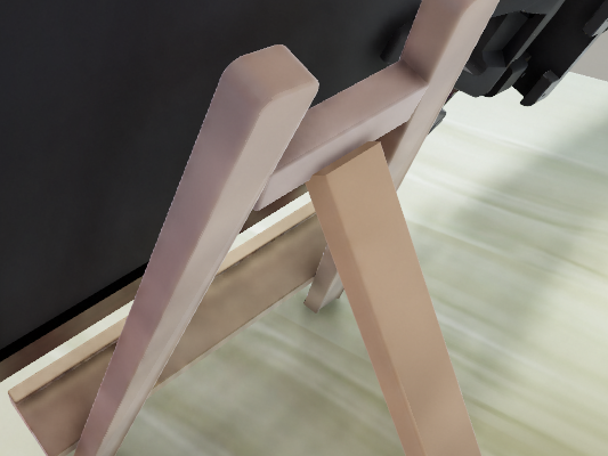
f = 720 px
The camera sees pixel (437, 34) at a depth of 184 mm.
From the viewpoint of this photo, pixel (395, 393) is 218 mm away.
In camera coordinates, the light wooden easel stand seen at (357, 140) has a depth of 197 mm.
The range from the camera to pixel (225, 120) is 148 mm.
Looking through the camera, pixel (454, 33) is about 181 mm away.
